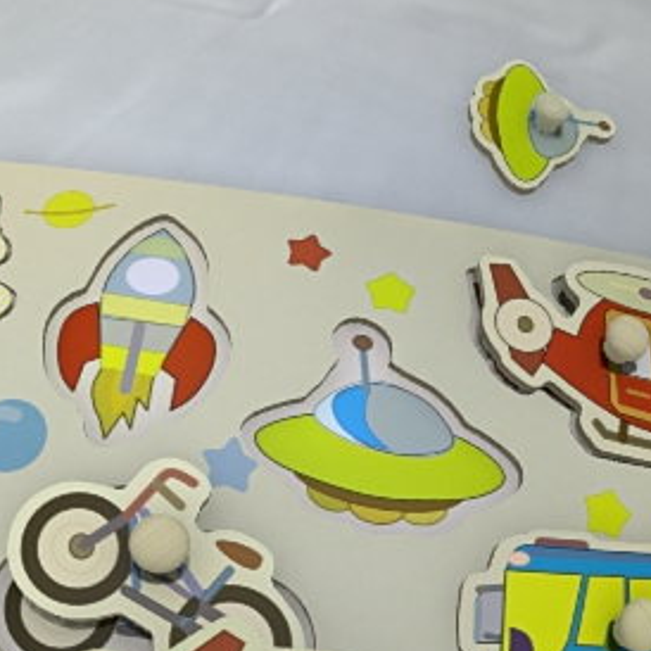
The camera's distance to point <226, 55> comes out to 25.8 cm.
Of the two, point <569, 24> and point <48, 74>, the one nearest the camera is point <48, 74>.
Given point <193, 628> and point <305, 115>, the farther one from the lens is point <305, 115>.
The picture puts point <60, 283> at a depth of 19.2 cm.
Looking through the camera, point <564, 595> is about 16.4 cm away.
